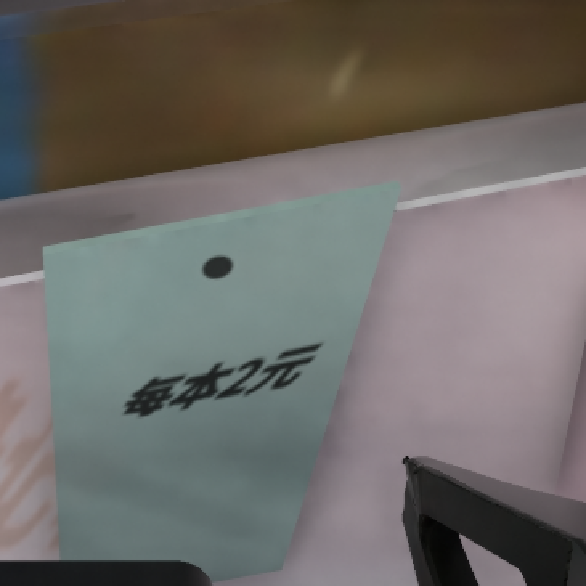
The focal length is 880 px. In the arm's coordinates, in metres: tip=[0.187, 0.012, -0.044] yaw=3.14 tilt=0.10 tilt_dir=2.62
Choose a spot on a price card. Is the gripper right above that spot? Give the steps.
Price card: pixel (211, 424)
Spot straight below the gripper: (181, 437)
Gap right in the image ~ 0.006 m
Gap up in the image ~ 0.003 m
Image right, in the arm's axes = (cos(yaw), sin(yaw)) = (cos(3.14), sin(3.14)) = (-1.000, 0.002)
Image up, in the arm's axes = (-sin(yaw), cos(yaw)) = (-0.002, -1.000)
Move = gap right * image right + gap up * image up = 0.006 * (-1.000, 0.002) + 0.003 * (-0.002, -1.000) = (-0.006, -0.003) m
Target = tip + move = (0.187, 0.012) + (-0.006, -0.003) = (0.181, 0.009) m
Length of the move = sqrt((-0.006)**2 + (-0.003)**2) = 0.007 m
Lined up (within 0.02 m)? 0.007 < 0.02, so yes
